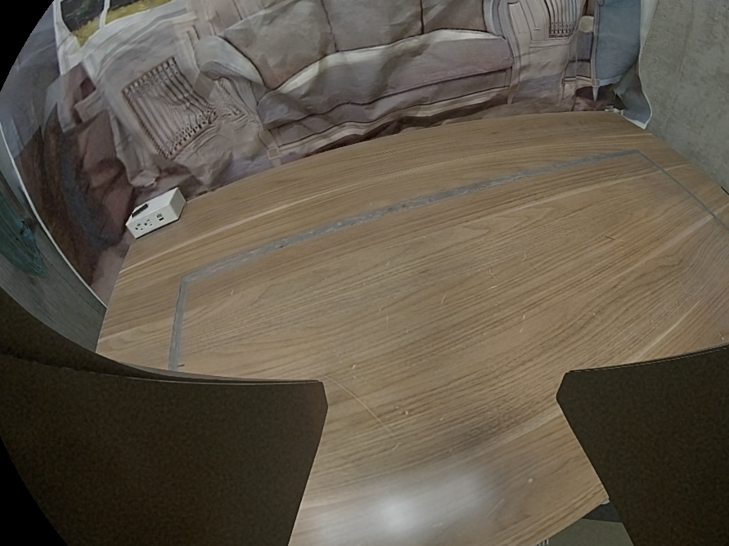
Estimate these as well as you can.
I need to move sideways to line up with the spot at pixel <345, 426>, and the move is 6.8 centimeters left.
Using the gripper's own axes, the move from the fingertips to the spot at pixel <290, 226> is 19.2 centimeters left, 4.6 centimeters down and 38.6 centimeters forward.
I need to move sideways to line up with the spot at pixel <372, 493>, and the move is 4.0 centimeters left.
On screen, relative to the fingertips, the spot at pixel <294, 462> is lower.
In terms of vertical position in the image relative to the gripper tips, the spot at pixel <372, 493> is further down.
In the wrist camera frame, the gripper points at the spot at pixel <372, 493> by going down.
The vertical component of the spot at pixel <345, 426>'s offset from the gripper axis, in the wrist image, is 17.4 centimeters down.
